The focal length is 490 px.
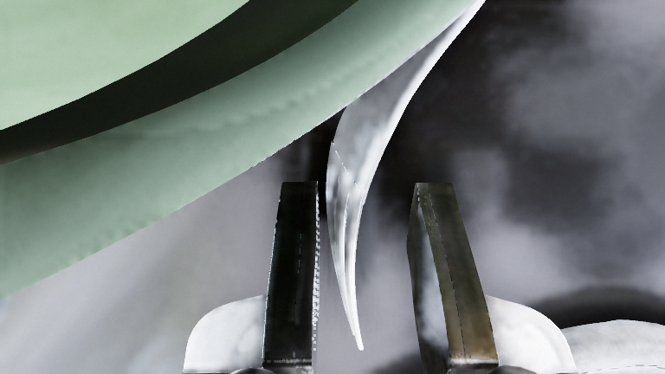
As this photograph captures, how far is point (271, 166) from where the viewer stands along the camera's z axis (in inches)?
4.34

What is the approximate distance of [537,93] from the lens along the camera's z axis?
0.094 meters

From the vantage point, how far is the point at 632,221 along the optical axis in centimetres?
10.2

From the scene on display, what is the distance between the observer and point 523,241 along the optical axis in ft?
0.354

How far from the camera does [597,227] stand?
0.104 metres

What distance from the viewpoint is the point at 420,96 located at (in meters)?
0.098

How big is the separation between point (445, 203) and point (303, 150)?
0.034 metres

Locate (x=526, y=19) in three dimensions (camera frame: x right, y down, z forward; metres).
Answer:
(0.035, -0.030, 0.088)

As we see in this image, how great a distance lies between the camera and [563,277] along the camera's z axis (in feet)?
0.362

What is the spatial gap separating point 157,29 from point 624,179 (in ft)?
0.296

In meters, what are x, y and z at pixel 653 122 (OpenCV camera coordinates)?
(0.060, -0.012, 0.092)

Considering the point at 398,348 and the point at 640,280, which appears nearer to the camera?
the point at 640,280

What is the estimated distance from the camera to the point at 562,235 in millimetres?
106

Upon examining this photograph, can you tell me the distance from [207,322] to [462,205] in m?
0.059

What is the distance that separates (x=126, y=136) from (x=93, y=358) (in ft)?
0.407

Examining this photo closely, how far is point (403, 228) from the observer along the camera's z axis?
0.112 metres

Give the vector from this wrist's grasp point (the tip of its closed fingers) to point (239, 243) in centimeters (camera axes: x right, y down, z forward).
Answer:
(-3.0, 0.8, 1.8)

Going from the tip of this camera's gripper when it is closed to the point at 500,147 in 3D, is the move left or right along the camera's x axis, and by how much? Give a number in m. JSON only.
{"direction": "right", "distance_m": 0.027}

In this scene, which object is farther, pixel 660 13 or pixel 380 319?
pixel 380 319

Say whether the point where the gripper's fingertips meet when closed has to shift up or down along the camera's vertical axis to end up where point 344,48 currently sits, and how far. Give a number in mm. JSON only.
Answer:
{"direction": "up", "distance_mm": 22}

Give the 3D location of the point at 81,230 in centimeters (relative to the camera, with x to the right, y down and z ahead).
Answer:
(-1.4, 0.2, 2.7)

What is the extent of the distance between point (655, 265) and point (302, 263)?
0.255 ft

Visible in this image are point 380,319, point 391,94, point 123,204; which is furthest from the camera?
point 380,319

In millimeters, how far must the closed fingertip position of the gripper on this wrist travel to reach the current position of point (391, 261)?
19

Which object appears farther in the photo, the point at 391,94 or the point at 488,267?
the point at 488,267

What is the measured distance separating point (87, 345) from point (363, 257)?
0.302 ft

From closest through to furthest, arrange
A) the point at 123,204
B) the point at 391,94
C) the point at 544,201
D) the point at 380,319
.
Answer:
the point at 123,204 < the point at 391,94 < the point at 544,201 < the point at 380,319
